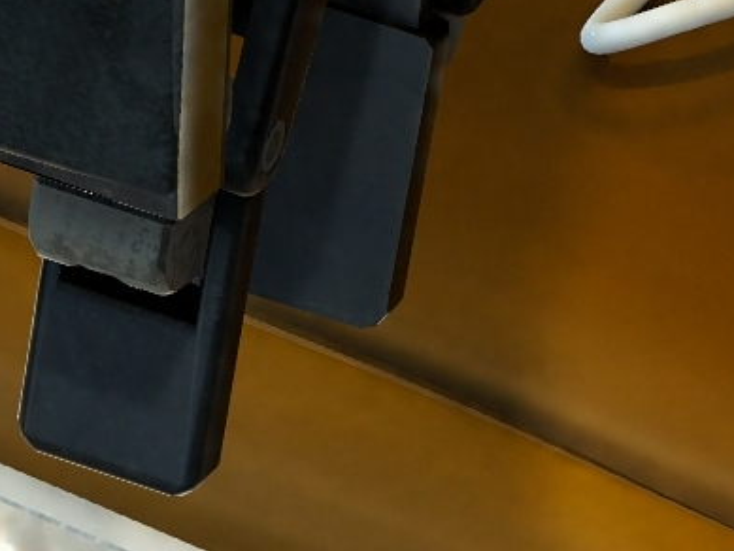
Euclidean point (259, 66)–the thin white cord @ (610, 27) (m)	0.537
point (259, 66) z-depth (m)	0.557
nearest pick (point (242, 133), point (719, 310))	point (242, 133)
